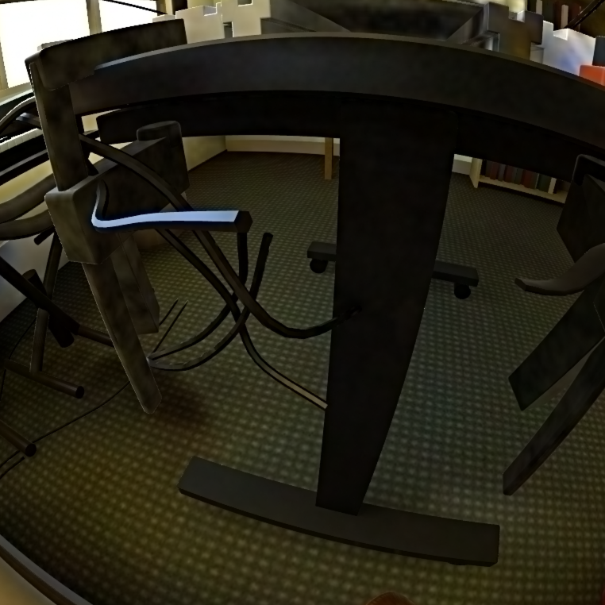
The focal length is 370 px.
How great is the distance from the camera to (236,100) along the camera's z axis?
24.3cm

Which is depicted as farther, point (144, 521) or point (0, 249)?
point (0, 249)

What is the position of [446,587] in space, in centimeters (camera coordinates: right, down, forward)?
(28.1, 51.8, 50.7)

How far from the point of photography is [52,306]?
926 mm

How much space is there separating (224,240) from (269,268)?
32.5 cm

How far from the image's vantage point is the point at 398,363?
0.328 m

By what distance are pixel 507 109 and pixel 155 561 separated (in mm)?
791

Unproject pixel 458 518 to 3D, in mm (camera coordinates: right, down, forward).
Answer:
(329, 432, 621)

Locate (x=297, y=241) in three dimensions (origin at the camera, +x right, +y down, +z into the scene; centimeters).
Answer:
(-2.0, -25.4, 154.0)

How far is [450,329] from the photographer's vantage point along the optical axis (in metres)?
1.096

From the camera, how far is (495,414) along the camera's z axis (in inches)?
32.78

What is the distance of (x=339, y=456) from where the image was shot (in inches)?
17.66

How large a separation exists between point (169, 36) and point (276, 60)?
4.44 inches

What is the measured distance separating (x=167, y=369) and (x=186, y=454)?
0.586 metres

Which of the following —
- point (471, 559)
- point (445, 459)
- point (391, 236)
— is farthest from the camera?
point (445, 459)

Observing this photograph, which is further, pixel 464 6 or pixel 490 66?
pixel 464 6

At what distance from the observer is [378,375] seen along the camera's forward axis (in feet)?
1.129

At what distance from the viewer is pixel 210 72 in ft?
0.397

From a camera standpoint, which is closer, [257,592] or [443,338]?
[257,592]

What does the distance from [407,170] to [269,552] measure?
2.185 feet

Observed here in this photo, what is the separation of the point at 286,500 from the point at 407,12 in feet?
2.211

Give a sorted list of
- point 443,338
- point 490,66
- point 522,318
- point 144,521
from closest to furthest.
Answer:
point 490,66
point 144,521
point 443,338
point 522,318

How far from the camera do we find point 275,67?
114 mm
